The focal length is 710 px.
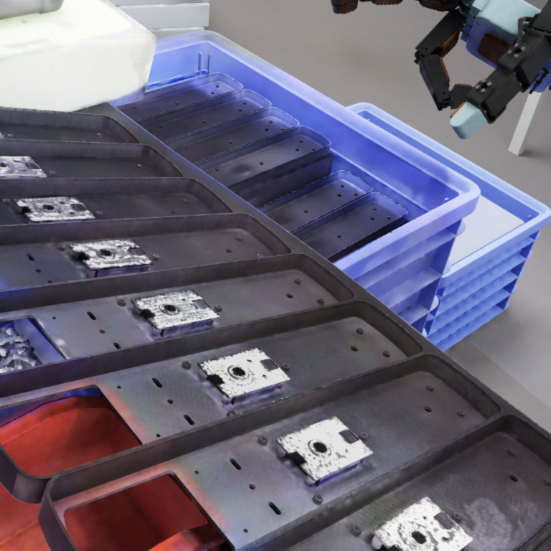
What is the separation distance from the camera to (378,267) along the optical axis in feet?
3.242

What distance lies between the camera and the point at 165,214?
2.145 feet

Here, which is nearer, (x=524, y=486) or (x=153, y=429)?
(x=153, y=429)

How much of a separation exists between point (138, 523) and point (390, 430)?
0.175 m

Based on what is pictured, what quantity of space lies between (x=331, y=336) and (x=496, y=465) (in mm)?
153

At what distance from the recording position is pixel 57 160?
67.3 centimetres

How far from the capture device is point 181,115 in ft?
3.978

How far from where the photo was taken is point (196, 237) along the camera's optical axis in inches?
24.76

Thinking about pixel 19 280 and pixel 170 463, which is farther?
pixel 19 280

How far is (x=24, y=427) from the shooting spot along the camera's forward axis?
404mm

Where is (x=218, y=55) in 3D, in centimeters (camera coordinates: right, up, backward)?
(-10.8, 41.8, -135.7)

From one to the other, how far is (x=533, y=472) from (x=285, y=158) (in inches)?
29.47

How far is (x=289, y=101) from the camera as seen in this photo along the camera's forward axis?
125.8cm

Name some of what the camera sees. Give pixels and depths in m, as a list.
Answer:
- dark grey tray [258,156]: 1.147 m

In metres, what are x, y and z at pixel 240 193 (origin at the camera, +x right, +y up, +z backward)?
(-0.052, 0.123, -1.067)

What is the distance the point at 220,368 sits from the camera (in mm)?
457

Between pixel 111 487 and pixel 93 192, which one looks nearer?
pixel 111 487

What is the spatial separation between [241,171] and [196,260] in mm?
531
